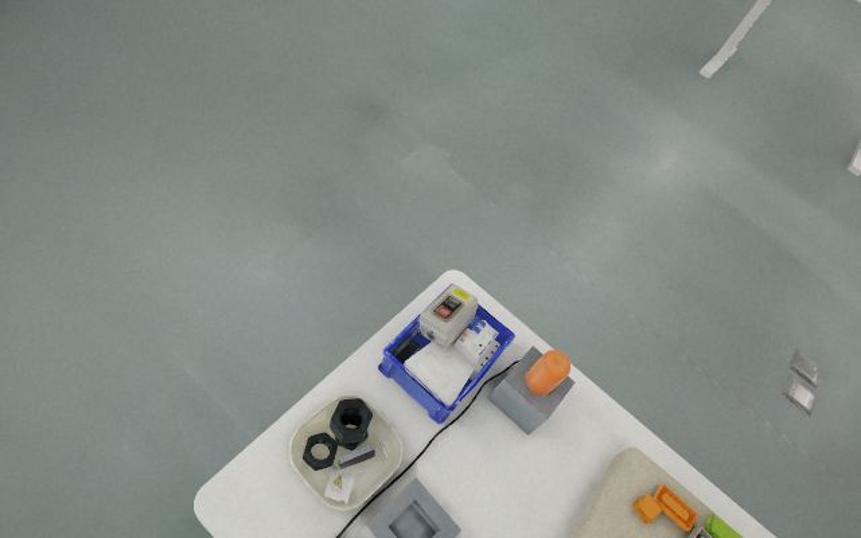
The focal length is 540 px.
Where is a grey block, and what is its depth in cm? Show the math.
Pixel: (522, 408)
Edges: (509, 372), (554, 410)
Size in pixels = √((554 - 509)² + (410 - 372)²) = 59 px
Actual size ≈ 8.9 cm
Distance from the camera = focal length × actual size / size in pixels = 540 × 8.9 / 59 = 81.5 cm
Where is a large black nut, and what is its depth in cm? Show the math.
Pixel: (345, 435)
Edges: (340, 441), (361, 399)
Size in pixels = √((361 - 340)² + (441 - 399)²) = 47 px
Actual size ≈ 6.6 cm
Distance from the camera = focal length × actual size / size in pixels = 540 × 6.6 / 47 = 75.8 cm
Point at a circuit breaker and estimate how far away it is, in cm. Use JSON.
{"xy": [476, 350], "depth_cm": 88.7}
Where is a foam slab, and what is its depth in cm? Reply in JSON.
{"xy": [627, 475], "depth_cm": 85.4}
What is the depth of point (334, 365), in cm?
169.2
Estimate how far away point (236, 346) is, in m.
1.650
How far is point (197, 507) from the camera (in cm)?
73.0
